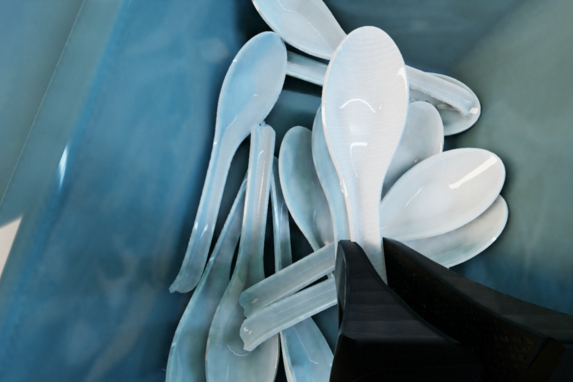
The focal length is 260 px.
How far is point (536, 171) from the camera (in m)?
0.13
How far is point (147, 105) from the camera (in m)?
0.10
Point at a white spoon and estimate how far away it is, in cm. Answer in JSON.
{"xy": [370, 108], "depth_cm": 12.6}
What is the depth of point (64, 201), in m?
0.08
